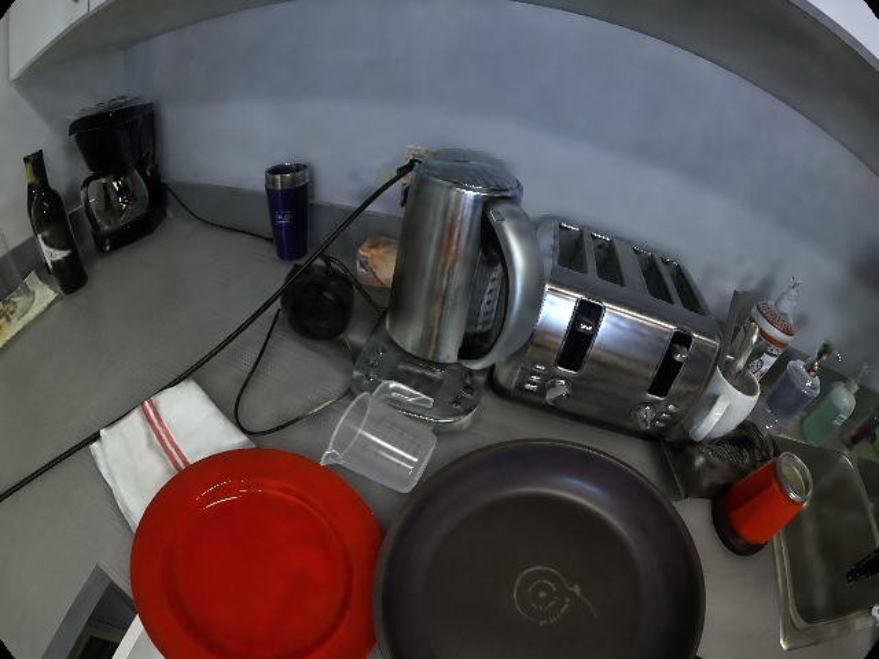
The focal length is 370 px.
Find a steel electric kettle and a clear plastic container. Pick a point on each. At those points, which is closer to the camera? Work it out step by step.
Steel electric kettle: at (458, 293), depth ≈ 41.0 cm
Clear plastic container: at (396, 464), depth ≈ 32.0 cm
Comparison: 32.0 < 41.0
Closer to the camera: clear plastic container
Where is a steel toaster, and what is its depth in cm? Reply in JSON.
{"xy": [600, 332], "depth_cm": 37.6}
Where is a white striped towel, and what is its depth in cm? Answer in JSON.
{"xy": [135, 464], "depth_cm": 29.3}
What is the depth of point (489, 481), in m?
0.363
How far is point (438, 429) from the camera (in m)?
0.414
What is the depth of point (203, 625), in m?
0.206
